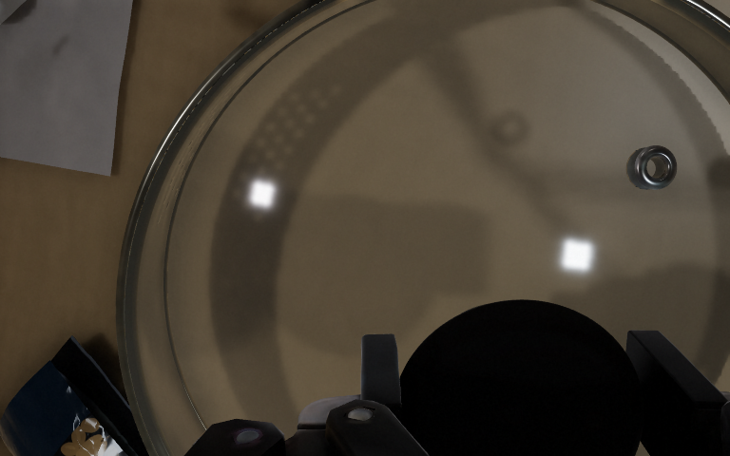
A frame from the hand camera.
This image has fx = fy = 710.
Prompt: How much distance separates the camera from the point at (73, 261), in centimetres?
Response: 24.3 cm

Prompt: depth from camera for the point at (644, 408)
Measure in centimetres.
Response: 15.2 cm

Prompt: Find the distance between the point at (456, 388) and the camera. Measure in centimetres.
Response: 14.7 cm

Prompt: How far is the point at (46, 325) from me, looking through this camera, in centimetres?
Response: 24.9 cm

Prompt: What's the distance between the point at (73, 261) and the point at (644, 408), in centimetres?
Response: 18.6 cm

